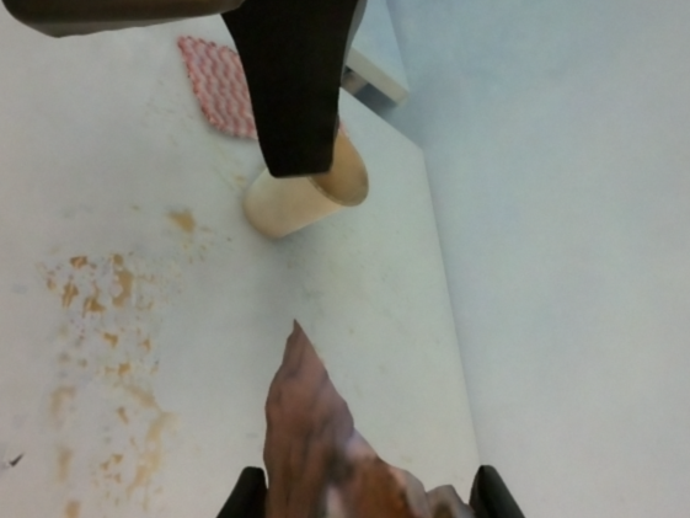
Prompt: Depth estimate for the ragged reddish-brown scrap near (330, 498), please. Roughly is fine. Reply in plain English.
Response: The ragged reddish-brown scrap near (330, 498) sits 9cm from the camera.

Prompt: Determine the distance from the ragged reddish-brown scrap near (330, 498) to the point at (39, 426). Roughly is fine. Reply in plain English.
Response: Measured point to point, the ragged reddish-brown scrap near (330, 498) and the point at (39, 426) are 18cm apart.

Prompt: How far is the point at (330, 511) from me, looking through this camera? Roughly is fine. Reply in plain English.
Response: The camera sees the point at (330, 511) at a depth of 9cm.

